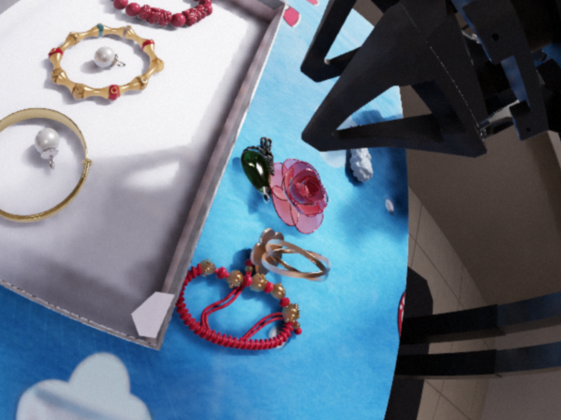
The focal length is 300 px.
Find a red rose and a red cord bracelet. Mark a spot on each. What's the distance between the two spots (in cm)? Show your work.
Red rose: pixel (292, 184), depth ≈ 18.1 cm
Red cord bracelet: pixel (255, 282), depth ≈ 15.8 cm
Offset across the image ≈ 6.1 cm
Depth offset = 18.1 - 15.8 = 2.3 cm
Straight-line distance = √(offset across the image² + depth offset²) = √(6.1² + 2.3²) = 6.5 cm
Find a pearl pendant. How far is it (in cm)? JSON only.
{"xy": [49, 139], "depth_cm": 11.9}
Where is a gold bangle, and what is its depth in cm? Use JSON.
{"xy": [51, 212], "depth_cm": 11.8}
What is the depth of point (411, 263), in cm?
130.4
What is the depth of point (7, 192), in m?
0.113
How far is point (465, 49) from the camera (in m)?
0.054
